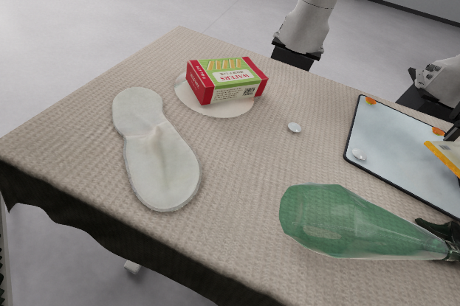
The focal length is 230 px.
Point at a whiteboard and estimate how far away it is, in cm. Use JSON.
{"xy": [434, 182], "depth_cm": 45.7}
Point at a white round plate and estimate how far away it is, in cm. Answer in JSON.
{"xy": [222, 110], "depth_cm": 48.6}
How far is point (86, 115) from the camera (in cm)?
41.8
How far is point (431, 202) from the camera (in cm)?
41.9
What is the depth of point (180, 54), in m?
0.631
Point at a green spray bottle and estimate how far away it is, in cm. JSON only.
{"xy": [374, 234], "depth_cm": 27.5}
